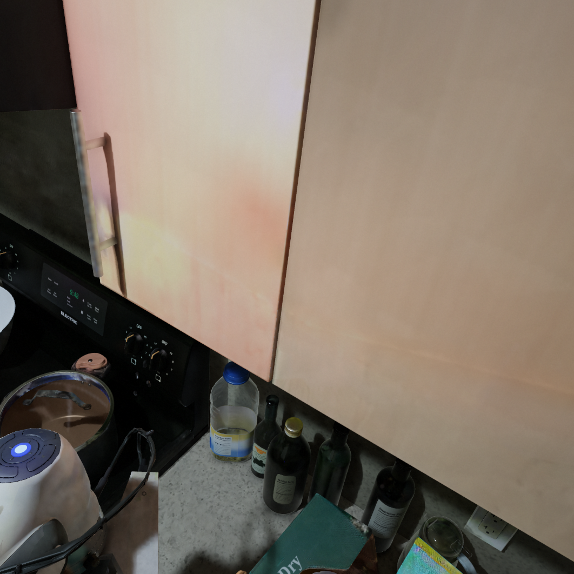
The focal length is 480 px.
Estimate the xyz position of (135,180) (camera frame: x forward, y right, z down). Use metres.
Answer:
(0.533, -0.169, -0.118)

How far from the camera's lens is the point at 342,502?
42.33 inches

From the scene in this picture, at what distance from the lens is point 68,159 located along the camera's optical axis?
44.11 inches

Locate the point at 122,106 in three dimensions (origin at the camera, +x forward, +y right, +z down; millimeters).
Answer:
(493, -170, -187)

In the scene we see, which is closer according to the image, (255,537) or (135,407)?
(255,537)

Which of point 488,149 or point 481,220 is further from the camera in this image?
point 481,220

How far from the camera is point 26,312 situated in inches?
54.36

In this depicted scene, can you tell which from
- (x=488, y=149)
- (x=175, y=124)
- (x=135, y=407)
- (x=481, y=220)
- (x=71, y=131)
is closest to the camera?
(x=488, y=149)

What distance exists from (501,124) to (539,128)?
0.022m

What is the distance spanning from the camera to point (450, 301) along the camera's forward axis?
38.2 cm

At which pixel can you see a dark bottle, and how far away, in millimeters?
[384, 524], 928 millimeters

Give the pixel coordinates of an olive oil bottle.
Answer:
(280, 495)

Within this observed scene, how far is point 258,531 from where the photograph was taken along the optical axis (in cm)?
100.3

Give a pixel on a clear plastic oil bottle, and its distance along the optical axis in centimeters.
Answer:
(226, 398), 100.4 centimeters

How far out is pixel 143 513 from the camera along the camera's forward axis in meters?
0.584

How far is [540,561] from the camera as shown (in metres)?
0.845

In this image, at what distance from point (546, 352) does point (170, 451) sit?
908 mm

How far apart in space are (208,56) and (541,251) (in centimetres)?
30.5

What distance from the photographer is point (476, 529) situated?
2.896 feet

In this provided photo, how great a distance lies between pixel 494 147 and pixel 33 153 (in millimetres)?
1195
